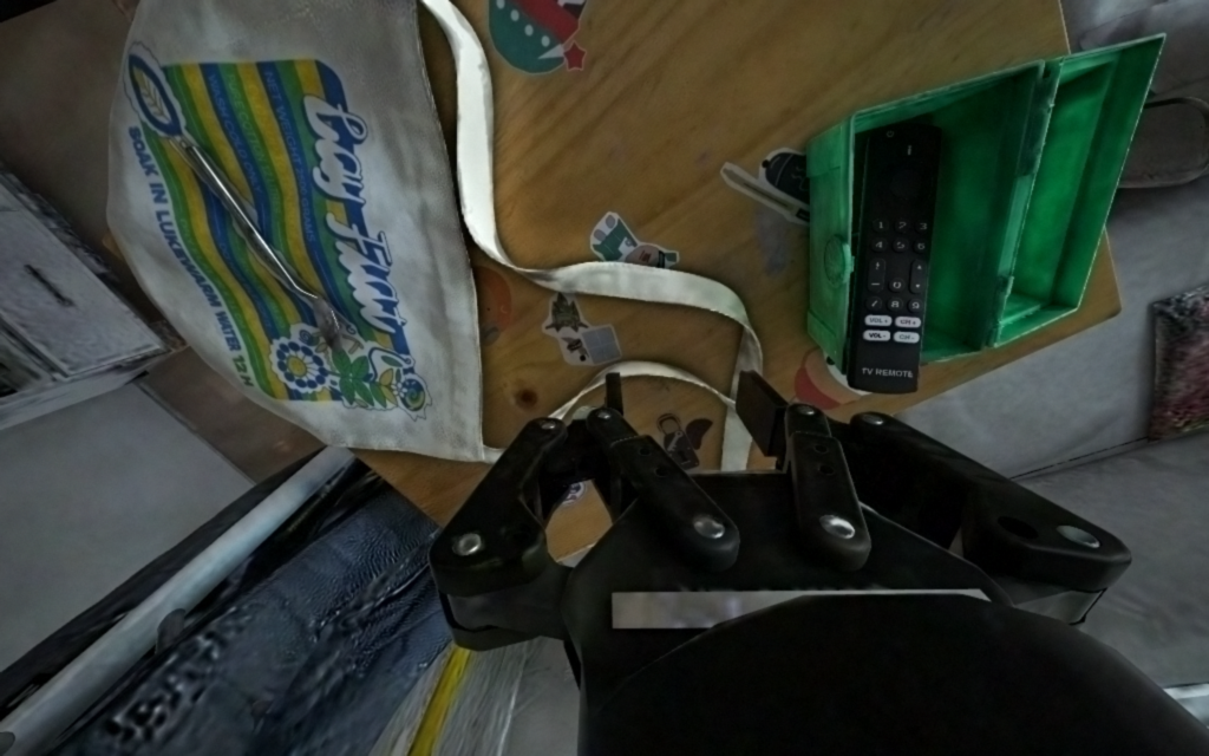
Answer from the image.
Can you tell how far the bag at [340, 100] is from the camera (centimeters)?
23.6 cm.
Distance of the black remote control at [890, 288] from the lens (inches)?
8.1 in.
